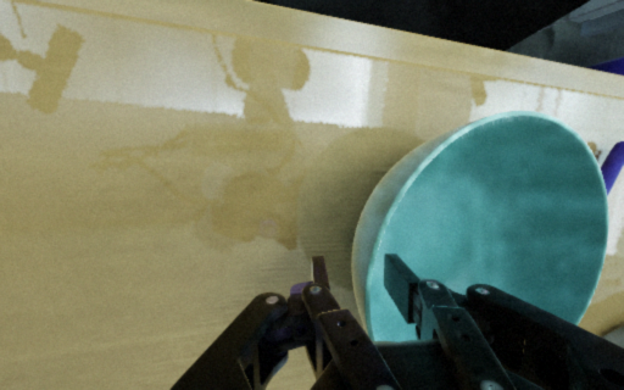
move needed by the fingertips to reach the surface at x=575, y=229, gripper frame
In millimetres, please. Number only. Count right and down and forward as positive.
[+155, -17, +17]
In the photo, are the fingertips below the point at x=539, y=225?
yes
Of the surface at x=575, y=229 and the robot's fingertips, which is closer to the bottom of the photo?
the robot's fingertips
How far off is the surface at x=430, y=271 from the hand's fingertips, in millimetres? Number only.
91
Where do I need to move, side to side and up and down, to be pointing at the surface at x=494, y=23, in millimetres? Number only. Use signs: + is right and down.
[+198, -214]
